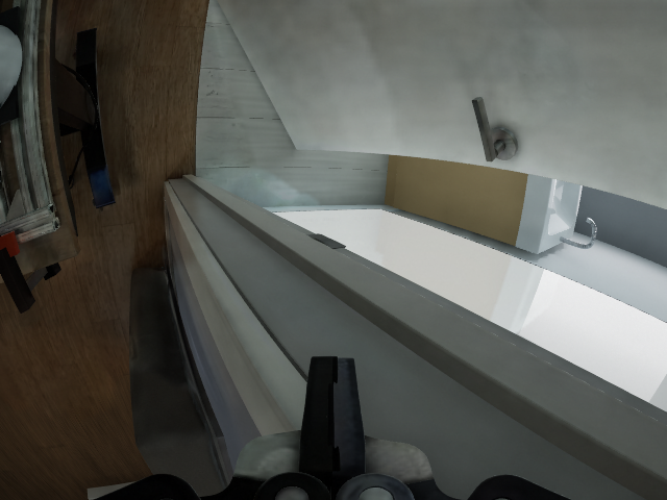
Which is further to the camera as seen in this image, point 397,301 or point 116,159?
point 116,159

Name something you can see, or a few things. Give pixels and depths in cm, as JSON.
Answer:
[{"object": "grey rectangular slab", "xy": [163, 432], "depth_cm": 38.5}]

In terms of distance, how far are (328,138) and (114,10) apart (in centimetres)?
98.8

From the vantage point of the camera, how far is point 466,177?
1189 millimetres

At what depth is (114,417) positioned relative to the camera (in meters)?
1.11

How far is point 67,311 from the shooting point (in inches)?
35.34

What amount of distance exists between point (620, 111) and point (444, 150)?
0.40m

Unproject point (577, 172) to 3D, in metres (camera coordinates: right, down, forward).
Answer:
(0.421, -0.134, 0.396)

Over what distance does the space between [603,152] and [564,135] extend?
0.246ft

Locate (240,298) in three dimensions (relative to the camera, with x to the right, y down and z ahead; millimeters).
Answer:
(-68, 35, 212)

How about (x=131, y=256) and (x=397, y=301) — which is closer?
(x=397, y=301)

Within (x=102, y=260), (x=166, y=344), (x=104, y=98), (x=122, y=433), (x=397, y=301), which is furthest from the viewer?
(x=122, y=433)

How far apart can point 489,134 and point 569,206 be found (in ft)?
4.04

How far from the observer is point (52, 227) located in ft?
0.96

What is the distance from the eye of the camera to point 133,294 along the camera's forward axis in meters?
0.83

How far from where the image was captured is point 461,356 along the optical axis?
0.426ft

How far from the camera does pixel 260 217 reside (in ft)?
1.28

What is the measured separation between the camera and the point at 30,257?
303 mm
